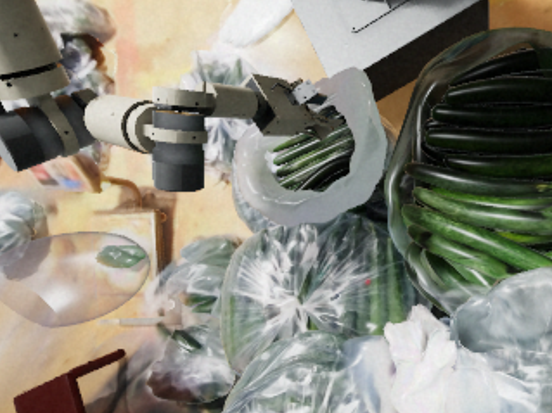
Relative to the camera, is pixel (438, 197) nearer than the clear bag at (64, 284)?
Yes.
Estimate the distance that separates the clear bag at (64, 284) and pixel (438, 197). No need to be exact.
50 inches.
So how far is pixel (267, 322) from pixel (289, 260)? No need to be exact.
6 inches.
